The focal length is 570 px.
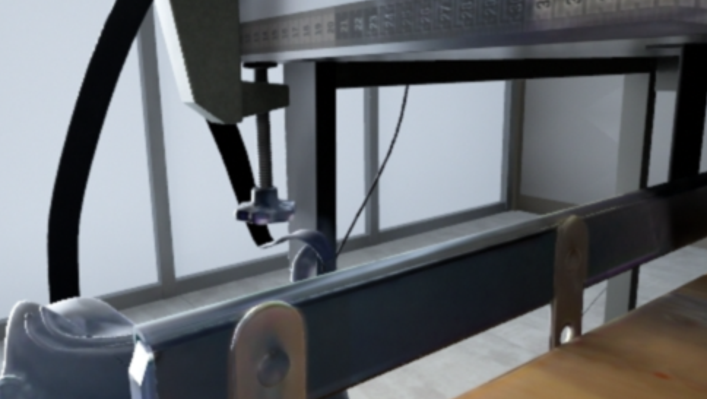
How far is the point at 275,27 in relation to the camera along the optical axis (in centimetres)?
30.0

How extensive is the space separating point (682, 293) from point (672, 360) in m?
0.056

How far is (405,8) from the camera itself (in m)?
0.225

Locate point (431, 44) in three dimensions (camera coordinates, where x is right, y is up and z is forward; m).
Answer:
(0.029, 0.059, 0.218)

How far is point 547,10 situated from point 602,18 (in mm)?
18

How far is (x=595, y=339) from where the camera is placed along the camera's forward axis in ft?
0.569

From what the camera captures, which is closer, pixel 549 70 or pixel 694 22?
pixel 694 22

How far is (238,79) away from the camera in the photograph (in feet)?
1.094

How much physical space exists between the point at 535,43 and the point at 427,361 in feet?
4.751

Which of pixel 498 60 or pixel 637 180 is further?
pixel 637 180

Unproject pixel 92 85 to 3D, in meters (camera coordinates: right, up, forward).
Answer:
(-0.172, 0.075, 0.364)

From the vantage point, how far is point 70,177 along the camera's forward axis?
372mm

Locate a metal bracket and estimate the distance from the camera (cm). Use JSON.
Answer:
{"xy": [256, 393], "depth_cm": 10.4}

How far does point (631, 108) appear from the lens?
2.280 ft

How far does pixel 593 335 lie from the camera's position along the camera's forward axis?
17.6 centimetres

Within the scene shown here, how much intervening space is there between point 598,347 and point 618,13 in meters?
0.094

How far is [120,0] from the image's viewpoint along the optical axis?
0.351 meters

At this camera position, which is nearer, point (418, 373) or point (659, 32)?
point (659, 32)
